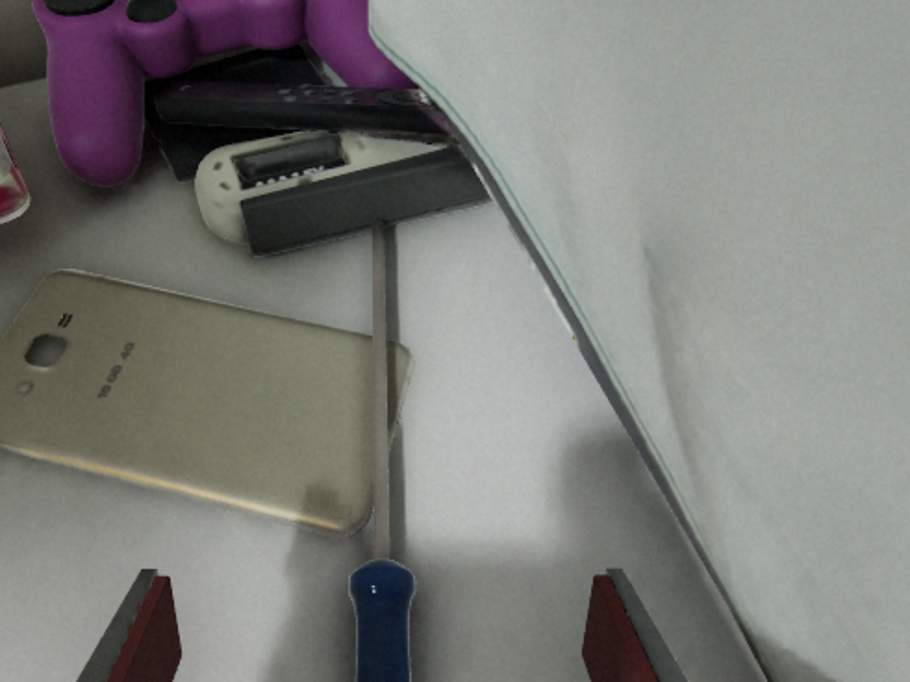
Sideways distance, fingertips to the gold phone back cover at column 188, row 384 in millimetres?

69 to the left

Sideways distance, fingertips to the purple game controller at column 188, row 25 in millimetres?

83 to the left

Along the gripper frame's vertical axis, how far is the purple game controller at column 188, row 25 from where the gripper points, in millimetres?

132 up

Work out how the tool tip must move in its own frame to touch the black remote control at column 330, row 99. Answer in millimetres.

21 to the left, 103 up, 186 forward

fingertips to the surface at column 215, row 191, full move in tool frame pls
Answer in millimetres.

66 to the left, 69 up, 161 forward

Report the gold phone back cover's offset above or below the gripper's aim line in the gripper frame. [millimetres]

11 up

